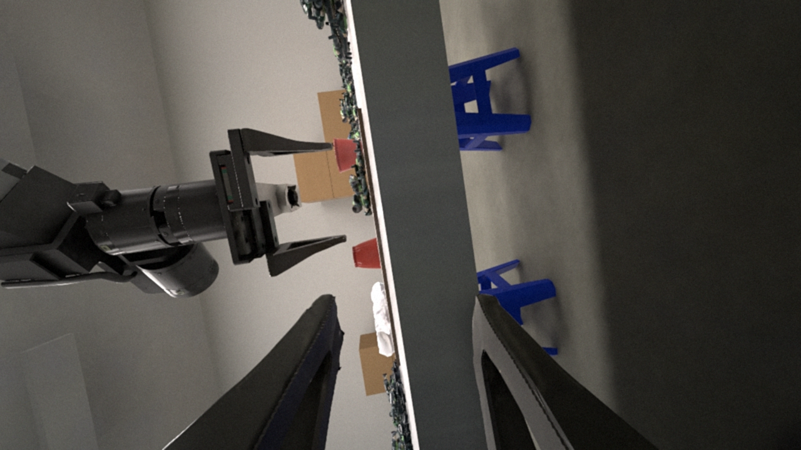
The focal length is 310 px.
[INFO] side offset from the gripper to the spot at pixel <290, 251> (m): 0.10 left
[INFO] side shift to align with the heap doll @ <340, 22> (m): 0.04 left
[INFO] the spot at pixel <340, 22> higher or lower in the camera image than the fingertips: higher
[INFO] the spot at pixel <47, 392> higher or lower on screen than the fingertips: lower
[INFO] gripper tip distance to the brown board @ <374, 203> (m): 0.11
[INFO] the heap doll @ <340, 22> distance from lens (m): 0.19
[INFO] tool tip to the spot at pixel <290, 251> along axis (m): 0.16
